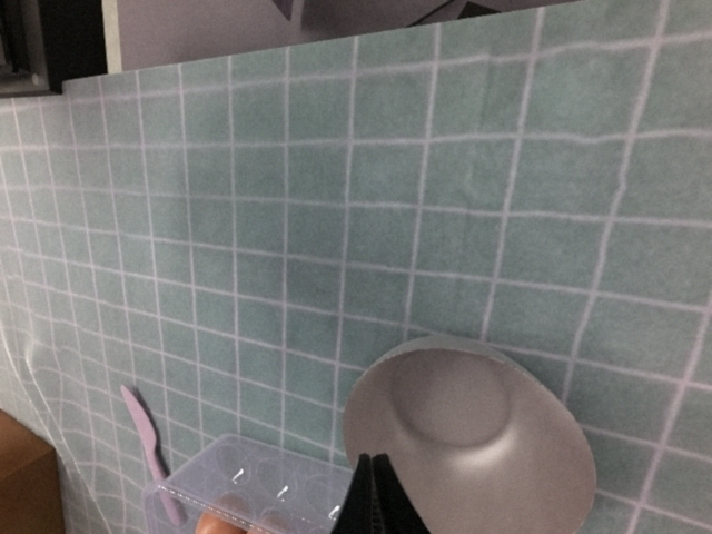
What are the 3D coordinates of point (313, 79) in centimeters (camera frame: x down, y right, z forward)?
(-12.2, -2.8, 16.5)

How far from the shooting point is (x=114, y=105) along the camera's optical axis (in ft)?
0.734

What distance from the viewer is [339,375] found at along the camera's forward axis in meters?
0.196

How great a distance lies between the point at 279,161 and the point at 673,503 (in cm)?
31.3

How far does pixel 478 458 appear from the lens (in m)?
0.166

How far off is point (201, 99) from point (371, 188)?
15.2 centimetres

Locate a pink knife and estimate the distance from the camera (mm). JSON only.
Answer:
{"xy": [140, 423], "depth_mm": 281}

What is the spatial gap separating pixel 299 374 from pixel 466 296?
14.4 centimetres

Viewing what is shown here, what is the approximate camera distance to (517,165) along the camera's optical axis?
13.8 centimetres

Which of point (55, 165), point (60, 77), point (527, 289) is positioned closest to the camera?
point (527, 289)

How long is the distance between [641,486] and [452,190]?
0.657 feet

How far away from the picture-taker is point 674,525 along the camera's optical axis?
0.467ft

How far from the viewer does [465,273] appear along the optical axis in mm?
155

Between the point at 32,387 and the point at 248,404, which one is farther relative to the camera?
the point at 32,387

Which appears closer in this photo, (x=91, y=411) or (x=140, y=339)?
(x=140, y=339)

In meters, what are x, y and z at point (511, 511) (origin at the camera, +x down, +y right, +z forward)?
(0.135, 0.086, 0.140)

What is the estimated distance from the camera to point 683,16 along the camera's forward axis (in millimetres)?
110

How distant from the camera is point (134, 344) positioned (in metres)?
0.272
